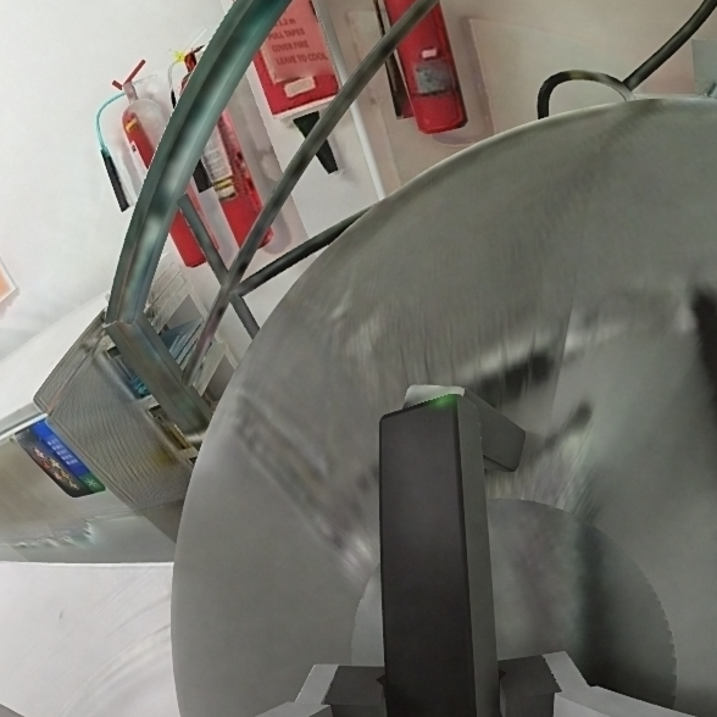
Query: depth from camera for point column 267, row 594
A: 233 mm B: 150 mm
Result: B
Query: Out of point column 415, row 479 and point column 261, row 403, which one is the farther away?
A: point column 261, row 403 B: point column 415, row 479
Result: A
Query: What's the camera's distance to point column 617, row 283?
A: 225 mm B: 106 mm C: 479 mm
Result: B
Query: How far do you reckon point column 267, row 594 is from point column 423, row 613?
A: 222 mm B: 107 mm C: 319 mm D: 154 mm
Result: B
